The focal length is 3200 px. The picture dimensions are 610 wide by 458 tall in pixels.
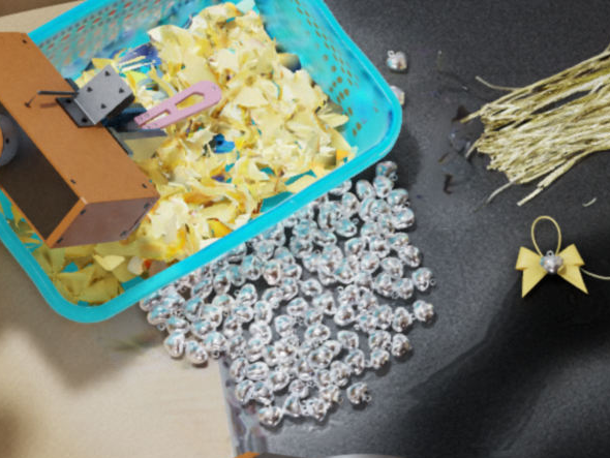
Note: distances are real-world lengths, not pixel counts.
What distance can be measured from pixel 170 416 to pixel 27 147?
0.246m

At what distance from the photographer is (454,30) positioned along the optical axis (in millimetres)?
2389

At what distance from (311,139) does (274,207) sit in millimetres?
60

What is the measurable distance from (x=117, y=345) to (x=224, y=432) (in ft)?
0.323

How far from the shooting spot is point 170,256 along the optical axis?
7.316 ft

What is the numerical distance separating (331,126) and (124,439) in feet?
0.935

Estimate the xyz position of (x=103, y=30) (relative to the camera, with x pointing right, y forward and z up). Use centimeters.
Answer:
(-14.5, 229.6, 14.3)

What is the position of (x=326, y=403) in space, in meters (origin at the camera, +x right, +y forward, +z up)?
(0.015, 2.235, -0.122)

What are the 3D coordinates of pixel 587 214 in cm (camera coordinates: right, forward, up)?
(20.5, 232.6, 1.1)

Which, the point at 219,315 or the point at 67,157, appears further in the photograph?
the point at 219,315

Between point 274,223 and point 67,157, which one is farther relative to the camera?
point 274,223

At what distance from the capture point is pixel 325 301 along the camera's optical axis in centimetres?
226.6

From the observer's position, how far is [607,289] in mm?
2299

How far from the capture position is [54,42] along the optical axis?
2.268 meters

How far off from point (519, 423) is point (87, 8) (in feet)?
1.387

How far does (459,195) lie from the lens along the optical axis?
2326 mm

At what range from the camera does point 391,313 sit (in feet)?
7.443

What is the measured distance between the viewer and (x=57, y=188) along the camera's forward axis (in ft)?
6.802

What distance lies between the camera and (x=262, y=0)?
7.678 ft

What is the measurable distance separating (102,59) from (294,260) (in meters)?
0.201
